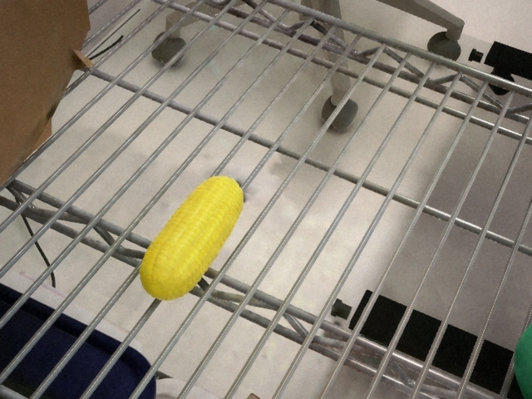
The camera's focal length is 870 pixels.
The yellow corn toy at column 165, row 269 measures 3.2 centimetres across.
